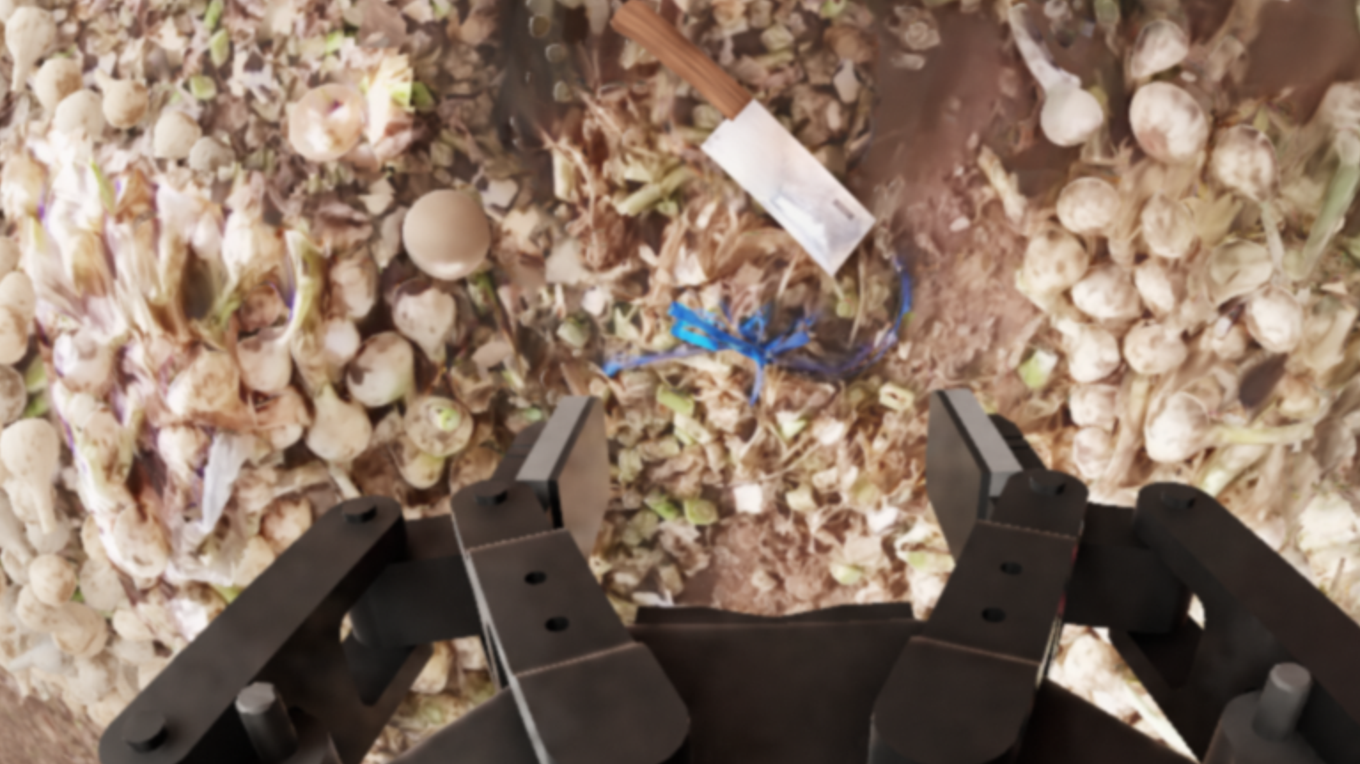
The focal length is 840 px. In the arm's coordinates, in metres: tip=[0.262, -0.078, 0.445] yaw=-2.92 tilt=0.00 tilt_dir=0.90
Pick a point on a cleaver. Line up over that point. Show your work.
Cleaver: at (749, 132)
Spot straight below the gripper: (760, 172)
Offset right in the picture: about -0.007 m
Offset up in the picture: about 0.027 m
Picture right, in the arm's axes = (cos(yaw), sin(yaw)) = (cos(-2.92), sin(-2.92)) = (-0.976, -0.220)
Picture up, in the arm's axes = (-sin(yaw), cos(yaw)) = (0.220, -0.976)
Move = offset right * picture right + offset up * picture up = -0.007 * (-0.976, -0.220) + 0.027 * (0.220, -0.976) = (0.013, -0.025) m
Target = tip + move = (0.262, -0.078) + (0.013, -0.025) = (0.275, -0.103) m
Length of the move = sqrt(0.013^2 + (-0.025)^2) = 0.028 m
Lined up to begin with (within 0.02 m)? 0.028 >= 0.02, so no
